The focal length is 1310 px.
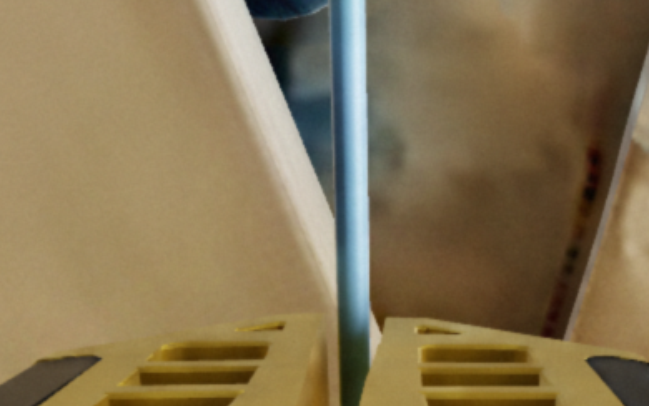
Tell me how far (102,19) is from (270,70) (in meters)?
0.035

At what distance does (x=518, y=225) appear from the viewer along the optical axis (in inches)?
11.52

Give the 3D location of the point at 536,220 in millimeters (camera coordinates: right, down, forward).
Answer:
(47, 4, 291)

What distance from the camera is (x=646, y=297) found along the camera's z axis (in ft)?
0.925

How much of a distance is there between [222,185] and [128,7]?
0.118ft

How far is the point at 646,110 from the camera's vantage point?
268 mm

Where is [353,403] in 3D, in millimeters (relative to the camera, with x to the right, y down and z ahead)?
(3, 23, 147)

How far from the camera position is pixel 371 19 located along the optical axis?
28.6 cm

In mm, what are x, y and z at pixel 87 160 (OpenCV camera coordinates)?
(-43, -8, 244)

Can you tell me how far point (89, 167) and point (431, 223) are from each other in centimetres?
8.8

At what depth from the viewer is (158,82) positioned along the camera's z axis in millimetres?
236

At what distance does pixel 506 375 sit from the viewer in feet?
0.378

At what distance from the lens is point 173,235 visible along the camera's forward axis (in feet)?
0.810

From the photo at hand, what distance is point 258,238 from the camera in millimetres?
245

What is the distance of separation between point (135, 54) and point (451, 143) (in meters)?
0.085

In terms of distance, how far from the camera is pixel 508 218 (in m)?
0.293
